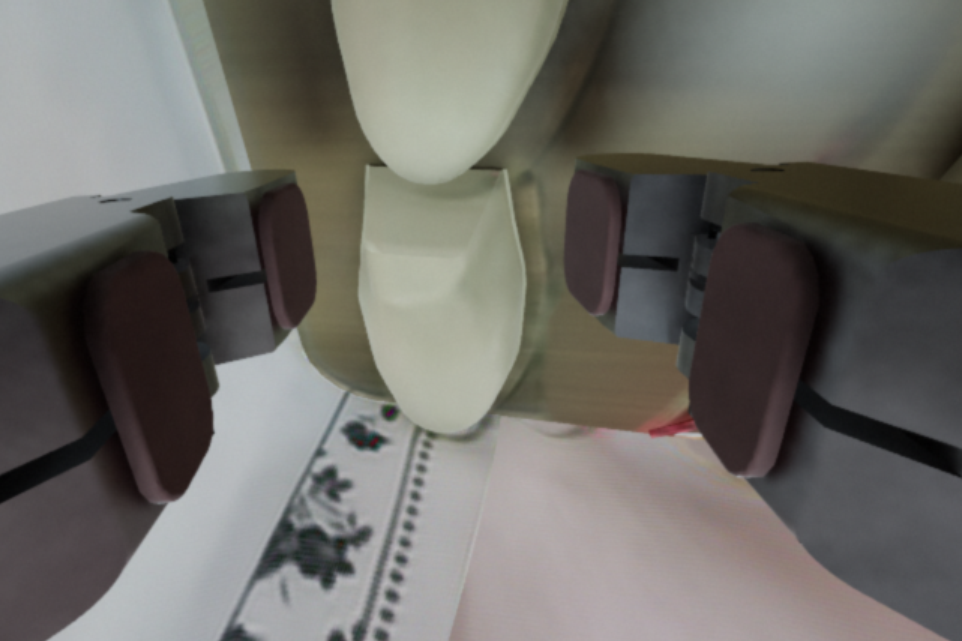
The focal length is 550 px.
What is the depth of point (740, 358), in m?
0.067
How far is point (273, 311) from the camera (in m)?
0.117
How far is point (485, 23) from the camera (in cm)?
15.2
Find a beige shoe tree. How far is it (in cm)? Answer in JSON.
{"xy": [465, 245], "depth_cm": 19.4}
